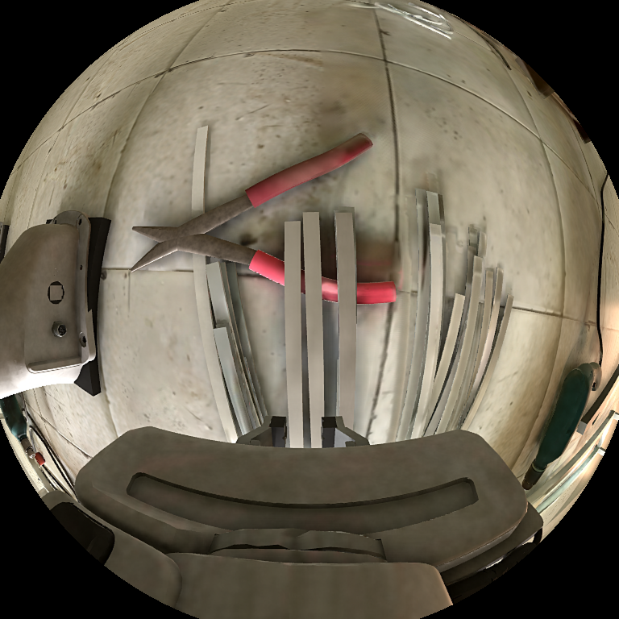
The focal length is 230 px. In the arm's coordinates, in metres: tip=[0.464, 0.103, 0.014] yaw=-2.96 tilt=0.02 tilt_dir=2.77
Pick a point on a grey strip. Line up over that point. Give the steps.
Grey strip: at (243, 422)
Going straight down, the gripper lands at: (304, 401)
Error right in the image ≈ -0.053 m
Error up in the image ≈ -0.015 m
Image right, in the arm's axes = (cos(yaw), sin(yaw)) = (cos(-2.96), sin(-2.96)) = (-0.984, -0.181)
Image up, in the arm's axes = (-sin(yaw), cos(yaw)) = (0.181, -0.984)
Move = error right × image right + error up × image up = -0.053 × (-0.984, -0.181) + (-0.015) × (0.181, -0.984) = (0.049, 0.024) m
New position = tip + move = (0.464, 0.103) + (0.049, 0.024) = (0.513, 0.127) m
Length of the move = √(0.049² + 0.024²) = 0.055 m
Lined up before moving (within 0.02 m)? 0.055 ≥ 0.02, so no
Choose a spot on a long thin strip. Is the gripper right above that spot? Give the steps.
Long thin strip: at (436, 299)
Going straight down, the gripper lands at: (304, 401)
Error right in the image ≈ 0.109 m
Error up in the image ≈ 0.088 m
Image right, in the arm's axes = (cos(yaw), sin(yaw)) = (cos(-2.96), sin(-2.96)) = (-0.984, -0.181)
Image up, in the arm's axes = (-sin(yaw), cos(yaw)) = (0.181, -0.984)
Move = error right × image right + error up × image up = 0.109 × (-0.984, -0.181) + 0.088 × (0.181, -0.984) = (-0.091, -0.106) m
New position = tip + move = (0.464, 0.103) + (-0.091, -0.106) = (0.373, -0.003) m
Length of the move = √((-0.091)² + (-0.106)²) = 0.140 m
Lined up (within 0.02 m)? 0.140 ≥ 0.02, so no
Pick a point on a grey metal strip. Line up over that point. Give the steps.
Grey metal strip: at (294, 351)
Going straight down, the gripper lands at: (304, 401)
Error right in the image ≈ -0.007 m
Error up in the image ≈ 0.050 m
Image right, in the arm's axes = (cos(yaw), sin(yaw)) = (cos(-2.96), sin(-2.96)) = (-0.984, -0.181)
Image up, in the arm's axes = (-sin(yaw), cos(yaw)) = (0.181, -0.984)
Move = error right × image right + error up × image up = -0.007 × (-0.984, -0.181) + 0.050 × (0.181, -0.984) = (0.016, -0.048) m
New position = tip + move = (0.464, 0.103) + (0.016, -0.048) = (0.480, 0.055) m
Length of the move = √(0.016² + (-0.048)²) = 0.051 m
Lined up before moving (within 0.02 m)? 0.051 ≥ 0.02, so no
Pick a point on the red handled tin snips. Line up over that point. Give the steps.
Red handled tin snips: at (202, 245)
Going straight down, the gripper lands at: (304, 401)
Error right in the image ≈ -0.081 m
Error up in the image ≈ 0.132 m
Image right, in the arm's axes = (cos(yaw), sin(yaw)) = (cos(-2.96), sin(-2.96)) = (-0.984, -0.181)
Image up, in the arm's axes = (-sin(yaw), cos(yaw)) = (0.181, -0.984)
Move = error right × image right + error up × image up = -0.081 × (-0.984, -0.181) + 0.132 × (0.181, -0.984) = (0.104, -0.115) m
New position = tip + move = (0.464, 0.103) + (0.104, -0.115) = (0.568, -0.012) m
Length of the move = √(0.104² + (-0.115)²) = 0.155 m
Lined up before moving (within 0.02 m)? 0.155 ≥ 0.02, so no
